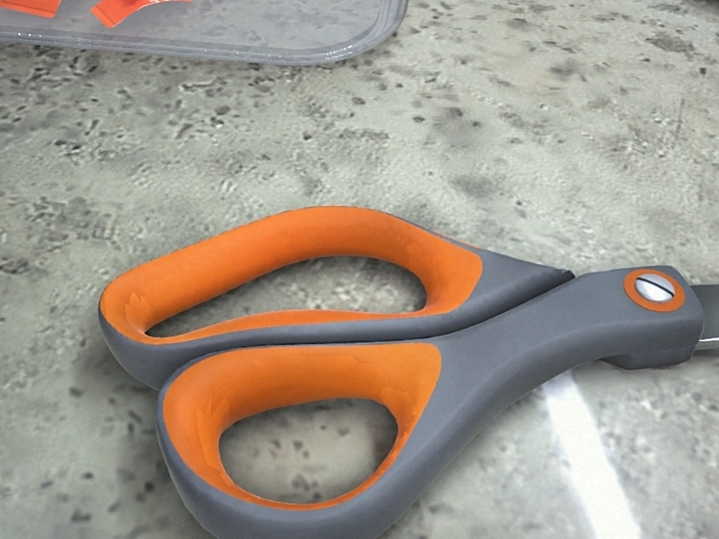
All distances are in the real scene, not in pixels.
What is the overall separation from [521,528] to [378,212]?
0.233ft

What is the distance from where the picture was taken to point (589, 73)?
0.853ft

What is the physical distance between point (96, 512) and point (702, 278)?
13.5 centimetres

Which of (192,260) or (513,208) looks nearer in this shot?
(192,260)

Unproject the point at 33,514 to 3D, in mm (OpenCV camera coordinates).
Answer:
(-57, 42, 160)

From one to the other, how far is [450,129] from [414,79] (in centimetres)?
2.4

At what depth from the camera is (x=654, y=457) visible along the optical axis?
0.171 metres

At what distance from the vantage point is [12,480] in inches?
6.48

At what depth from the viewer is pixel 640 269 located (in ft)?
0.614

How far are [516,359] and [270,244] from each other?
57 mm

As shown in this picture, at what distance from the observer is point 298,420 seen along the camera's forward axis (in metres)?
0.175

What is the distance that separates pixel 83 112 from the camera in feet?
0.795

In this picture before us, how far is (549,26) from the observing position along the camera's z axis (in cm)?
27.8

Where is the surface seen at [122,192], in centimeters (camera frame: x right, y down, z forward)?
(-5.7, -1.8, 22.0)

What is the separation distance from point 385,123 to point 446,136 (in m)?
0.016

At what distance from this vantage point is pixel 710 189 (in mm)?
225

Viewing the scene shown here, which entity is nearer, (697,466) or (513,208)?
(697,466)

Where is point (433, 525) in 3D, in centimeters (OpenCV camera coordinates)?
(1.3, 4.4, 16.0)

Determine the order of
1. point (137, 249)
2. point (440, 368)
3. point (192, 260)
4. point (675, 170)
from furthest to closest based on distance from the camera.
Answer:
point (675, 170), point (137, 249), point (192, 260), point (440, 368)

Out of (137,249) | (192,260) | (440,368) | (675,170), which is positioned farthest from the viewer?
(675,170)

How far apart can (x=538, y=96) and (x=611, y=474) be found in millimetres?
119

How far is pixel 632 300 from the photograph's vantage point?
18.1 cm
